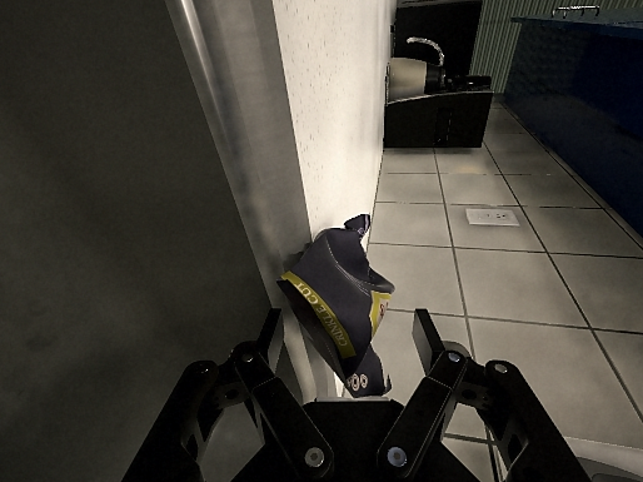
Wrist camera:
To center the spot at (614, 436) on the tool axis, the gripper moves 34.8 centimetres right and 25.2 centimetres down.
The spot at (552, 351) is located 44.7 centimetres from the end effector's fingertips.
To land the fingertips on the spot at (597, 431), translate the gripper 33.1 centimetres right, 25.1 centimetres down and 8.9 centimetres forward.
